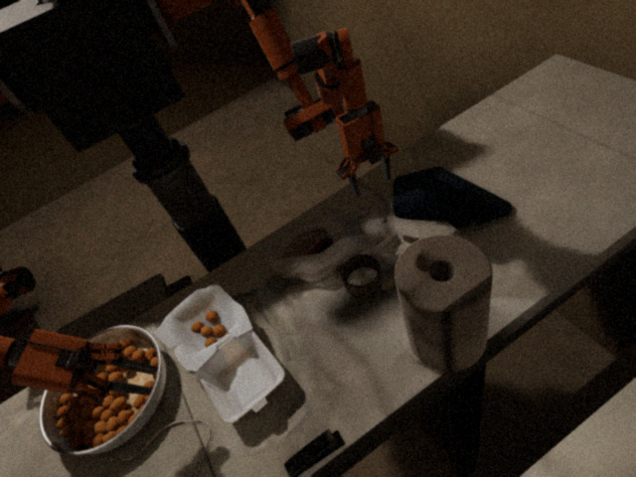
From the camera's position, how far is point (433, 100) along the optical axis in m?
1.97

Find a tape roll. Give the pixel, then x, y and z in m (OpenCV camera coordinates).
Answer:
(373, 264), at (0.121, 0.058, 0.958)

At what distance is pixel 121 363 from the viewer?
29.37 inches

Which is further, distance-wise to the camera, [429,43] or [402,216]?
[429,43]

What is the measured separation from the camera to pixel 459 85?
5.783 ft

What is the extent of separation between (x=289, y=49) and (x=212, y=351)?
2.223 ft

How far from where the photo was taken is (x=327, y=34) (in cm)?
72.6

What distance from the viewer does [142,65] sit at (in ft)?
3.13

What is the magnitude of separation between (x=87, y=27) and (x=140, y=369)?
0.67m

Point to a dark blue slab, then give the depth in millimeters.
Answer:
[434,194], 1055 millimeters

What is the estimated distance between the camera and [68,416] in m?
0.90

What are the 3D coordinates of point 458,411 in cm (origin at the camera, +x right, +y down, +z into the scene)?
(32.4, 40.0, 100.5)

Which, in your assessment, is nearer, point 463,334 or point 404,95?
point 463,334

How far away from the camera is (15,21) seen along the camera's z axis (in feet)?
2.72

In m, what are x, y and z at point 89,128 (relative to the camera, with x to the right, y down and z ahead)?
(-0.512, -0.247, 0.979)

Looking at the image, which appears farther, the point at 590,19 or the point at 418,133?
the point at 418,133

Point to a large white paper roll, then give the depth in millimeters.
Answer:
(432, 283), 662 millimeters

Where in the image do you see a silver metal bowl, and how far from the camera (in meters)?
[140, 419], 0.847 meters

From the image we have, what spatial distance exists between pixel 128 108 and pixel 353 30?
1578 mm

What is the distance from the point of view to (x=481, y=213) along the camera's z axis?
984 mm

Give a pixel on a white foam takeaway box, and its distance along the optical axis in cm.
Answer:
(236, 358), 91.0 cm

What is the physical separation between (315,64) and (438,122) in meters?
1.44

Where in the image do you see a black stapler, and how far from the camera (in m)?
(298, 460), 0.730 m
